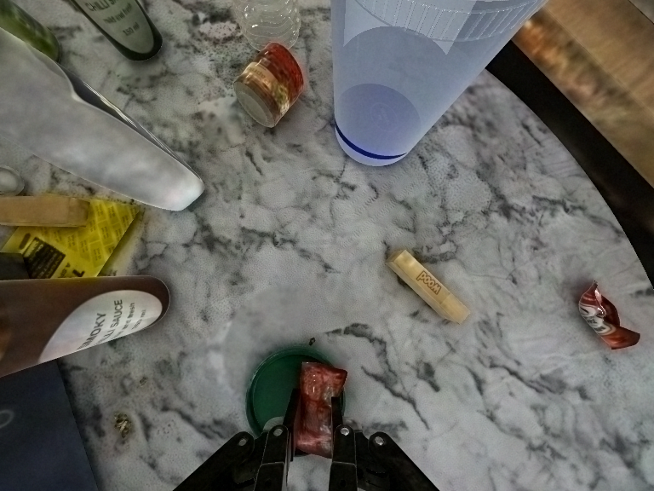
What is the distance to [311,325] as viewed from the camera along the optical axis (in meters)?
0.18

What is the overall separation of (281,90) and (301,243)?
0.14m

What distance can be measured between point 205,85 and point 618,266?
0.47 meters

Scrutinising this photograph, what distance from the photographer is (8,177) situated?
0.18 m

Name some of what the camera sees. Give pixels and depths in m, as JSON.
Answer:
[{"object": "white bottle", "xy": [141, 161], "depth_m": 0.119}, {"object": "sauce bottle", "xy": [98, 305], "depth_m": 0.122}, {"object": "small jar", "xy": [255, 85], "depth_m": 0.159}, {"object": "green bottle", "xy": [117, 26], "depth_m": 0.179}]

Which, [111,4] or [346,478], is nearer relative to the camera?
[346,478]

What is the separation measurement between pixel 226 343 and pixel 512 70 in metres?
0.43

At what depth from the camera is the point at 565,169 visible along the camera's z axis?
0.20 meters

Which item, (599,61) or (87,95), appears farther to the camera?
(599,61)

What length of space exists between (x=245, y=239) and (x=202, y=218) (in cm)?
4.9

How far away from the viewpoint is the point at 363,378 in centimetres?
17.4

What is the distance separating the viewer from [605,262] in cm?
19.0

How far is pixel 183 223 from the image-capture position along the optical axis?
0.621 feet

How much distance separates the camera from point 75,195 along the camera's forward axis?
0.627 feet

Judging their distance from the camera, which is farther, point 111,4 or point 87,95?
point 111,4

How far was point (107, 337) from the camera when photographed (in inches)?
5.21

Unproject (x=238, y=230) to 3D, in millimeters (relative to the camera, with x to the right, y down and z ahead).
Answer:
(-88, -15, 189)

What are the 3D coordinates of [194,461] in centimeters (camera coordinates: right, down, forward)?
(-11.5, 18.8, 16.4)
